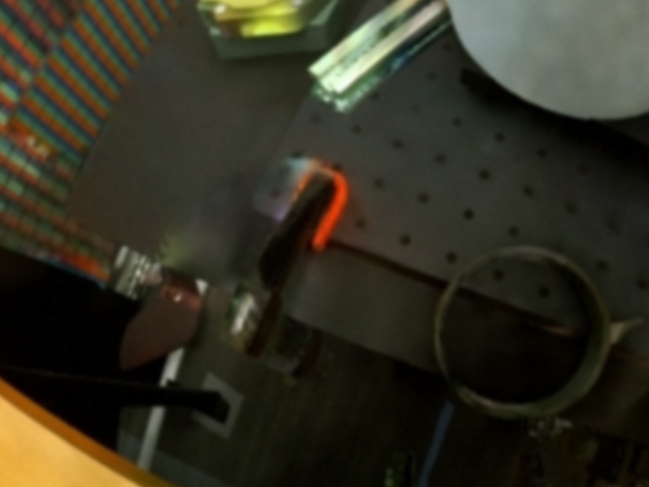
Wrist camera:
Input: Given the spot at pixel (296,395) and the spot at pixel (233,171), return the one farther from the camera. Tell me briefly.
Output: The spot at pixel (296,395) sits farther back.
Input: How far from the spot at pixel (128,200) is the spot at pixel (111,424)? Tell me briefly.
Output: Approximately 92.0 centimetres.
Input: quick q: the tape roll @ (592,305) farther from cam than the spot at pixel (206,342)? (yes/no)
Output: No
Input: Could you estimate how far the spot at pixel (111,424) is from the camera? Tell me briefly.
Output: I'd say 103.7 centimetres.
Input: Which of the two, the spot at pixel (574,167) or the spot at pixel (128,200), is further from the camera? Tell me briefly.
Output: the spot at pixel (128,200)
